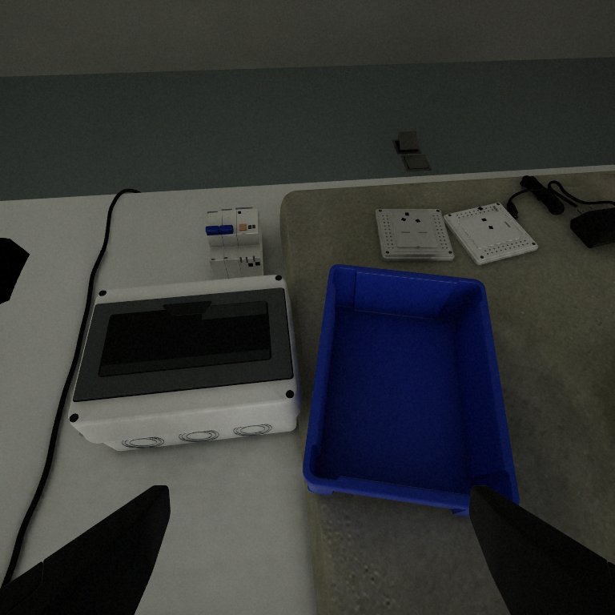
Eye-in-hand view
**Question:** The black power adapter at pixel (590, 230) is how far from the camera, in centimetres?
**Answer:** 45.5 cm

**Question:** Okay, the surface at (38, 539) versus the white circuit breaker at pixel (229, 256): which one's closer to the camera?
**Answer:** The surface at (38, 539)

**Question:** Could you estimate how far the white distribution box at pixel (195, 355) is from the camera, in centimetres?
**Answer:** 33.7 cm

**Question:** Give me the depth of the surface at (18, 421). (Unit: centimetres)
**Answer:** 39.9 cm

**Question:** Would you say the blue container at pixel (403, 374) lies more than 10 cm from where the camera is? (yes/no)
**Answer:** Yes

